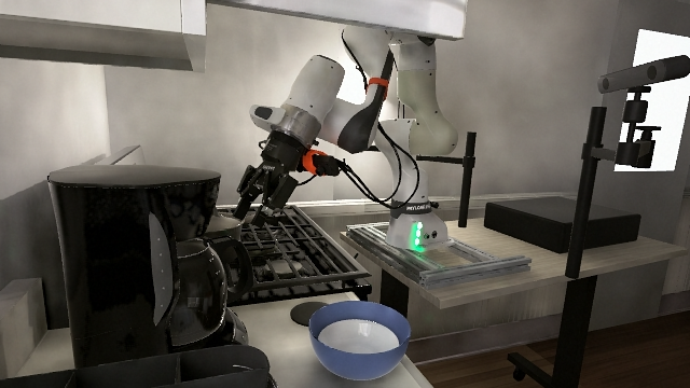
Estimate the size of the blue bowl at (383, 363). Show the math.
Real size ≈ 15.4 cm
Edges: (310, 340), (408, 340)
Size in pixels = 408 - 310 = 98 px
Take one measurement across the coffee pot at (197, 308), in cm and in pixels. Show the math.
Real size ≈ 16.2 cm
Edges: (209, 335), (216, 237)
Size in pixels = sqrt((216 - 209)^2 + (335 - 237)^2) = 98 px
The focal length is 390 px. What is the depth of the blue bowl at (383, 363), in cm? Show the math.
Distance from the camera = focal length * real size / size in pixels = 390 * 15.4 / 98 = 61.3 cm
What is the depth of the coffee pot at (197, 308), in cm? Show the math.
Distance from the camera = focal length * real size / size in pixels = 390 * 16.2 / 98 = 64.5 cm
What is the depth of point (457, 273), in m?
1.04
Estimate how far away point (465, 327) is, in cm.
220.1
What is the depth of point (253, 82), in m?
1.56
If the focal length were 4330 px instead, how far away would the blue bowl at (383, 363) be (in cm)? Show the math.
Distance from the camera = focal length * real size / size in pixels = 4330 * 15.4 / 98 = 680.4 cm
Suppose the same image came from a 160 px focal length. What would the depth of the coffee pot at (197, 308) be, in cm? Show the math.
Distance from the camera = focal length * real size / size in pixels = 160 * 16.2 / 98 = 26.4 cm
